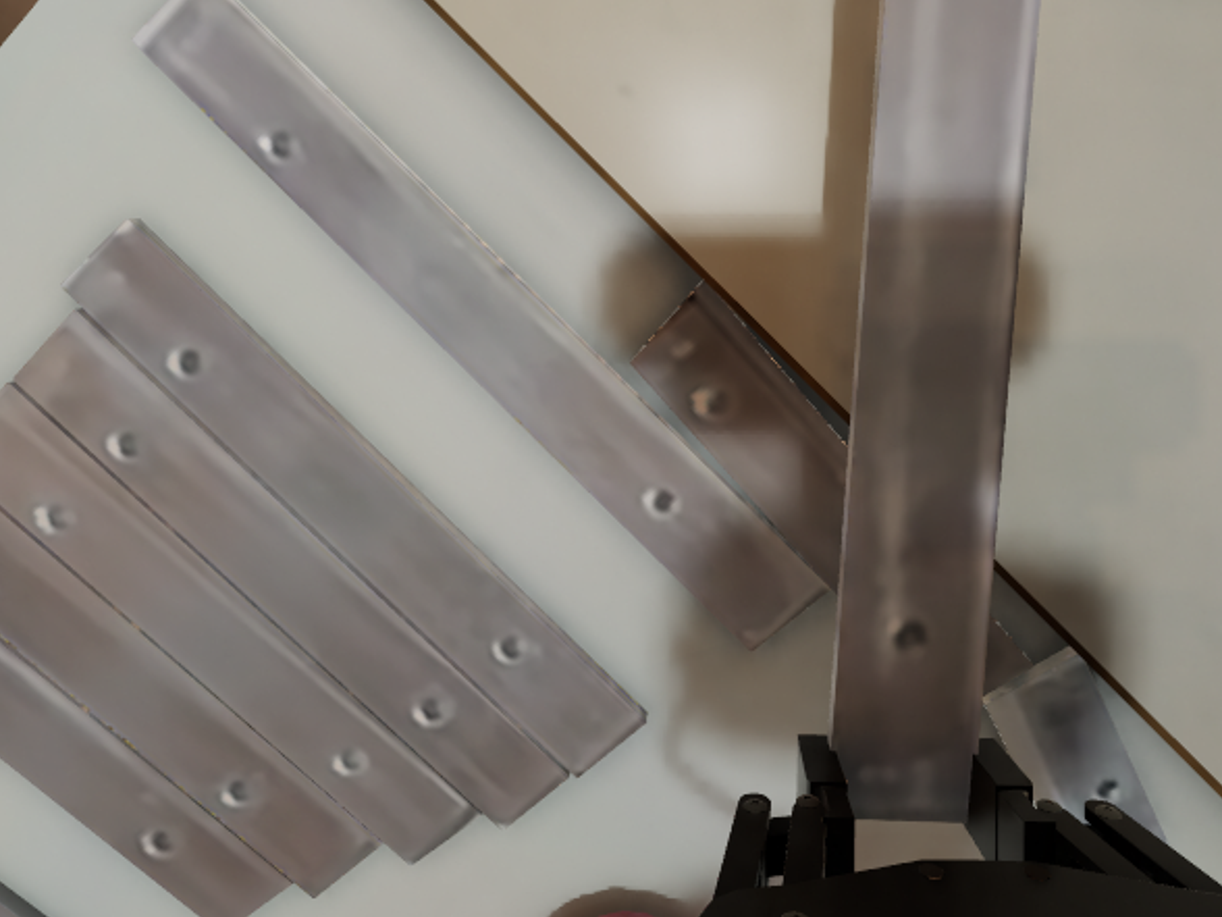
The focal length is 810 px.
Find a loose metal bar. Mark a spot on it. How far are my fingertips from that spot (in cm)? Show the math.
Where the fingertips would meet: pixel (897, 783), depth ≈ 17.5 cm
Loose metal bar: pixel (936, 541), depth ≈ 16.2 cm
Forward = object depth − fingertip depth = 16.2 − 17.5 = -1.3 cm
Right of the fingertips ≈ 0.5 cm
Down from the fingertips ≈ -5.5 cm
Straight-line distance = √(forward² + right² + down²) = √((-1.3)² + 0.5² + (-5.5)²) = 5.7 cm
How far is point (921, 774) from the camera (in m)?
0.17
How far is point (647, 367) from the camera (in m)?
0.23
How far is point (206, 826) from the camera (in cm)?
25.5
